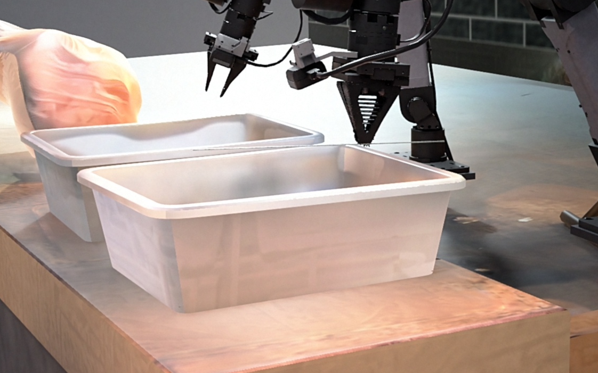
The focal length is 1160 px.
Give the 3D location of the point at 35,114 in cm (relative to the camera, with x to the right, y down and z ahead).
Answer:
(-52.0, -14.3, 228.3)

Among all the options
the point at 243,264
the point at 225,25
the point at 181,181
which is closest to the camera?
the point at 243,264

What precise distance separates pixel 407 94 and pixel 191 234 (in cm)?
88.6

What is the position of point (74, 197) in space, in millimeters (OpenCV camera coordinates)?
(-320, 15, 1648)

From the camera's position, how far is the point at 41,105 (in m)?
2.28

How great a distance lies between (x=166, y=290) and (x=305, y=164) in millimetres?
384

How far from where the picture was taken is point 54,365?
5.714ft

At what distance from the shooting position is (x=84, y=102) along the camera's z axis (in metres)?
2.32

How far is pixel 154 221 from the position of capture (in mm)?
1302

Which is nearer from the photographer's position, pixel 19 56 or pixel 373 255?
pixel 373 255

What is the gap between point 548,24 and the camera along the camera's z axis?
57.57 inches

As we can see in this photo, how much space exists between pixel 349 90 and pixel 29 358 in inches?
33.19

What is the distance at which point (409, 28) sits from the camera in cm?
206.7

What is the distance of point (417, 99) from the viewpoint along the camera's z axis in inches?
81.47

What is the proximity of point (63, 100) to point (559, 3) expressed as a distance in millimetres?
1193

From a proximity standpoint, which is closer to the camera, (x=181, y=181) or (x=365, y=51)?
(x=365, y=51)

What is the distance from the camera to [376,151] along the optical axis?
1607 mm
